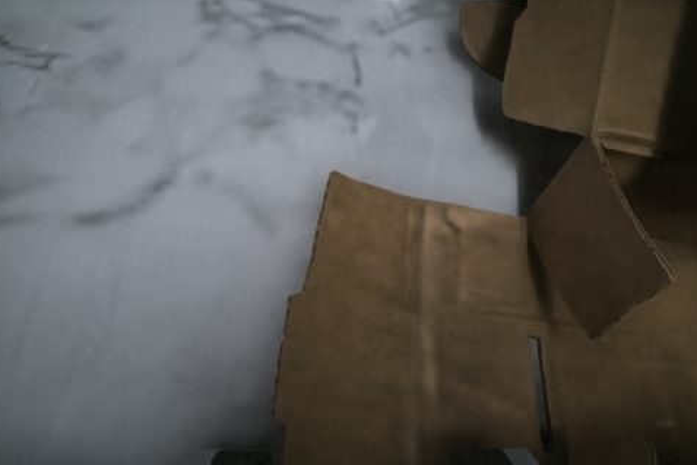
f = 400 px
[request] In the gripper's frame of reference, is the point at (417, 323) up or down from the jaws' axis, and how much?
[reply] up by 0.027 m
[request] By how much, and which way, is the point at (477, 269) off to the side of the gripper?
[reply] right by 0.033 m
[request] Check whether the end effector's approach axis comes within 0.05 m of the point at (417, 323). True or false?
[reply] true
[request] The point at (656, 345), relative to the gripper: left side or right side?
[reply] right
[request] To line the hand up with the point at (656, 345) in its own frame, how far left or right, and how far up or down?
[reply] right by 0.084 m / up by 0.018 m
